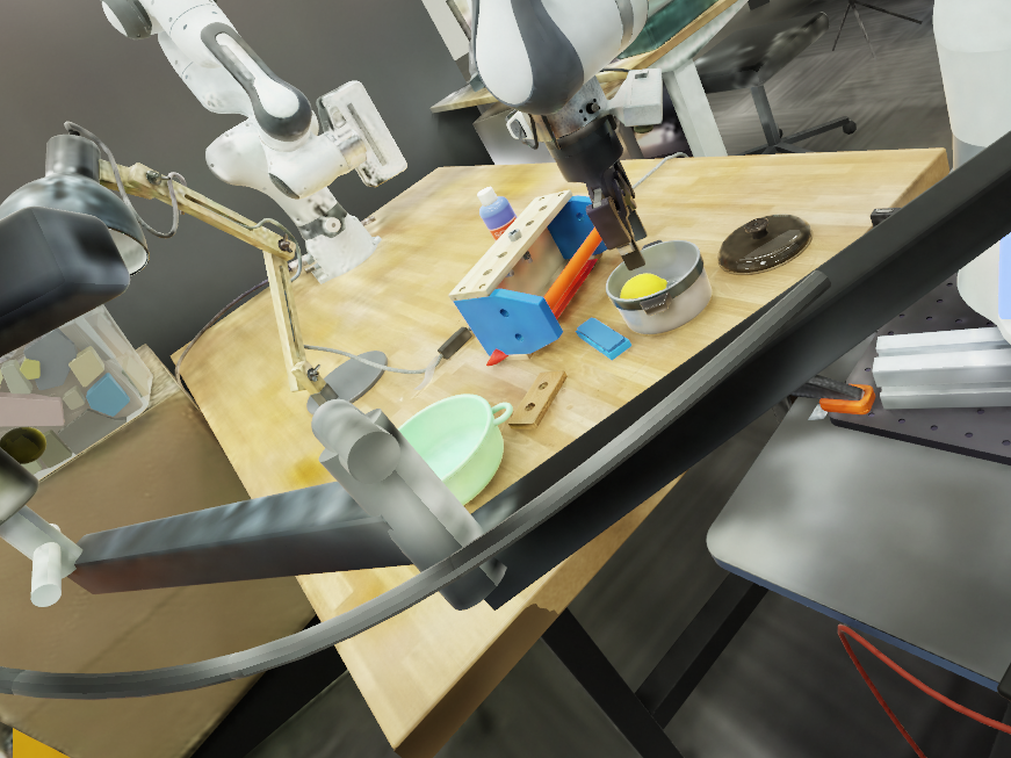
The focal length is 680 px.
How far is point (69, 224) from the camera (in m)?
0.213
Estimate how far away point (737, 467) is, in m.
1.638
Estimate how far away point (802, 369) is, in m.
0.187
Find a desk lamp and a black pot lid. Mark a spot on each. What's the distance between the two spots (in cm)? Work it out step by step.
Desk lamp: at (64, 180), depth ≈ 78.0 cm
Black pot lid: at (760, 236), depth ≈ 86.8 cm
Offset in the image plane ≈ 82.2 cm
Depth offset = 86.8 - 78.0 = 8.8 cm
Straight-line distance = √(offset in the image plane² + depth offset²) = √(82.2² + 8.8²) = 82.7 cm
